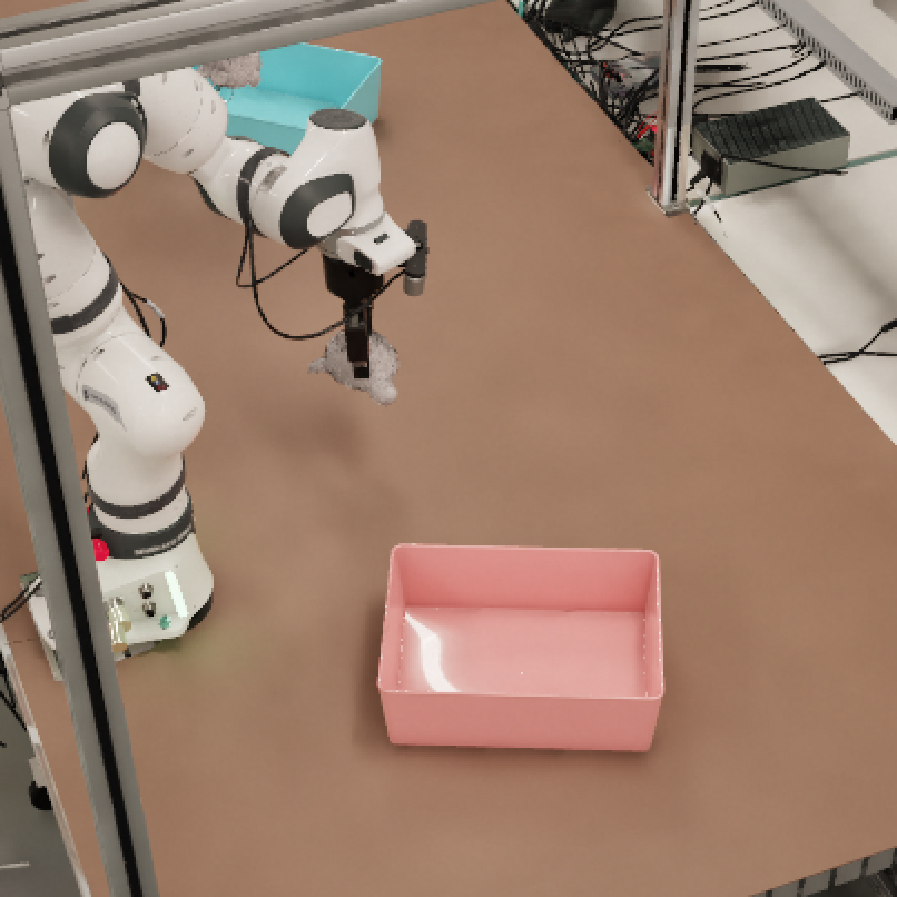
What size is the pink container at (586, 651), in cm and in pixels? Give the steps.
True span ≈ 32.9 cm
Edges: (382, 643), (663, 651)
Apparent span = √((663 − 382)² + (651 − 643)²) = 281 px
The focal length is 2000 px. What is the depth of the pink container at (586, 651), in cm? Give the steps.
Depth = focal length × true span / apparent span = 2000 × 32.9 / 281 = 234.2 cm
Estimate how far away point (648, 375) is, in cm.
282.2
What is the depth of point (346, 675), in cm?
241.4
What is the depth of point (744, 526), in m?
2.591
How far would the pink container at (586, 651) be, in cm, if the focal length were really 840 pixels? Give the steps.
Depth = focal length × true span / apparent span = 840 × 32.9 / 281 = 98.3 cm
